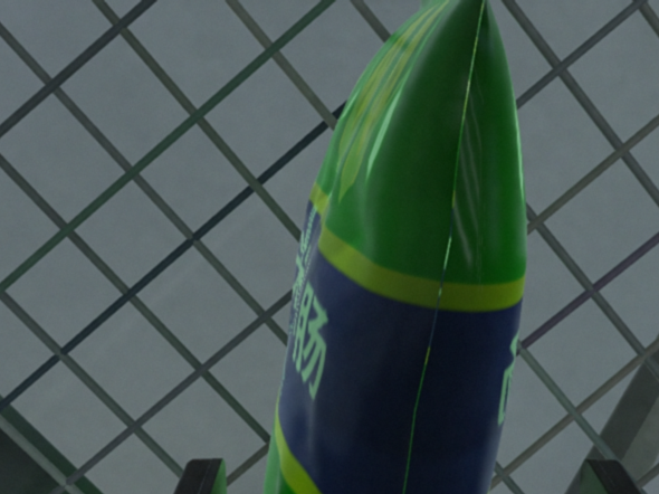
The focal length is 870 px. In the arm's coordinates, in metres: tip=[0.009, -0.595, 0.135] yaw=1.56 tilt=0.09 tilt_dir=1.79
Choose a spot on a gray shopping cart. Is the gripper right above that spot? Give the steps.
Gray shopping cart: at (5, 439)
Spot straight below the gripper: (365, 373)
Error right in the image: about -0.109 m
Error up in the image: about -0.027 m
Image right, in the arm's axes = (cos(yaw), sin(yaw)) = (cos(1.56), sin(1.56)) = (0.011, 1.000)
Image up, in the arm's axes = (-sin(yaw), cos(yaw)) = (-1.000, 0.011)
Move = error right * image right + error up * image up = -0.109 * (0.011, 1.000) + (-0.027) * (-1.000, 0.011) = (0.026, -0.109) m
New position = tip + move = (0.009, -0.595) + (0.026, -0.109) = (0.035, -0.704) m
Distance to move = sqrt(0.026^2 + (-0.109)^2) = 0.112 m
Lined up (within 0.02 m)? 0.112 >= 0.02, so no
